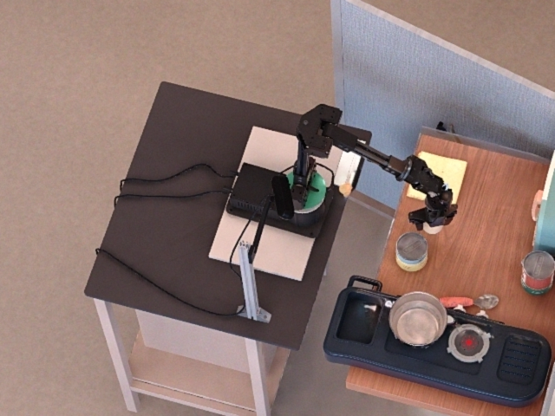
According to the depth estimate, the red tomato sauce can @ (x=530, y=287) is 14.6 ft from the camera.
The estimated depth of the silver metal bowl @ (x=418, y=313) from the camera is 14.5 ft.
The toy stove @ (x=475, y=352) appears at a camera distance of 14.4 ft.
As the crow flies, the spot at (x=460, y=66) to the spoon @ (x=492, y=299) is 1.6 ft.
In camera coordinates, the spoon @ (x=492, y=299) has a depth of 14.7 ft.
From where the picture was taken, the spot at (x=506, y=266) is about 14.8 ft away.
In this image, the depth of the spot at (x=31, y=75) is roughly 18.4 ft.
